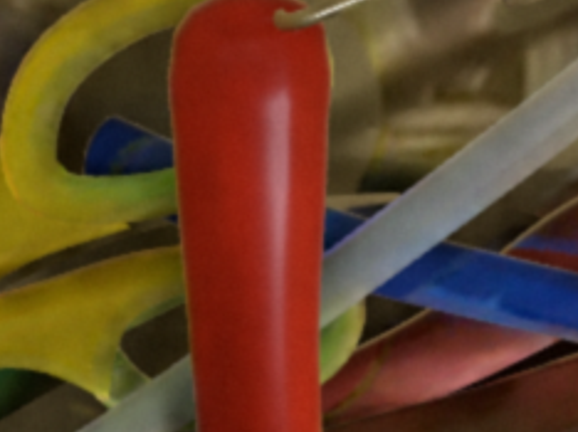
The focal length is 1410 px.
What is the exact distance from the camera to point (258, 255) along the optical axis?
149mm

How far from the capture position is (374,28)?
0.167 metres

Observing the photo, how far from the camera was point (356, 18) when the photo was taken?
0.545ft

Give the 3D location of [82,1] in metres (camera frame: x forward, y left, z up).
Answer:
(0.159, 0.023, 0.024)

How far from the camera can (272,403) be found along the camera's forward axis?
6.09 inches

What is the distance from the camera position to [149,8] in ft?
0.493

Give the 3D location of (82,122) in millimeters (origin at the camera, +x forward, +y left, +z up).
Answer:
(174, 25, 11)

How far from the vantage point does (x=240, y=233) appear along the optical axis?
148 millimetres

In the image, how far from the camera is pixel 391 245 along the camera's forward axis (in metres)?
0.160

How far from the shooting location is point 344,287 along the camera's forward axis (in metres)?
0.163

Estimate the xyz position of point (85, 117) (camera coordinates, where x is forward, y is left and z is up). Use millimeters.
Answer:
(173, 25, 12)

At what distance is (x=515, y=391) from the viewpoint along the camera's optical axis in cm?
18.4

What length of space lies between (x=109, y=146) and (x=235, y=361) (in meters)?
0.032
